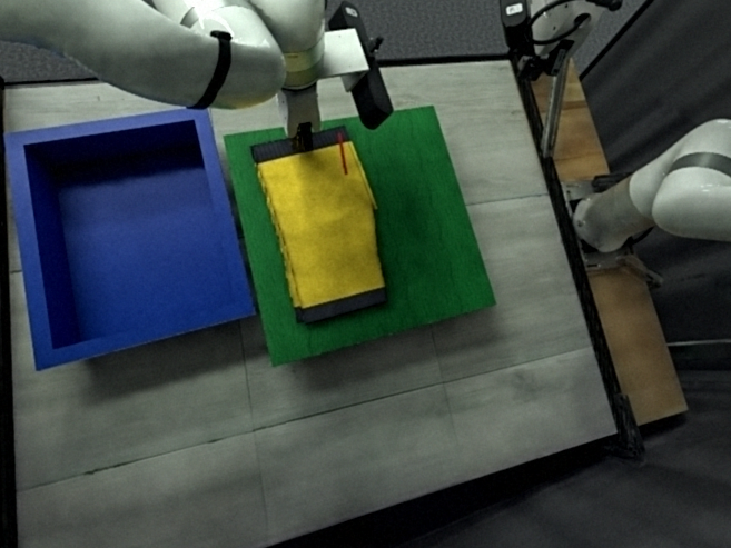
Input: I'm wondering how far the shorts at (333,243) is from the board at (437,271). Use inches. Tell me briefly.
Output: Roughly 6.8 inches in a straight line.
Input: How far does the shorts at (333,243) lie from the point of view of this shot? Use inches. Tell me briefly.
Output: I'd estimate 27.1 inches.
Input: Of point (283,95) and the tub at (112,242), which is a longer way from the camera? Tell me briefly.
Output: The tub at (112,242) is the farther one.
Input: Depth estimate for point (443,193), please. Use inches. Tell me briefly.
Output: Depth: 28.7 inches.
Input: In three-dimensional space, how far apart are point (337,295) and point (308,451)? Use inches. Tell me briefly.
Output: That's roughly 9.8 inches.
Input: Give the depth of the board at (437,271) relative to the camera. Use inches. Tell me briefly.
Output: 27.6 inches from the camera.
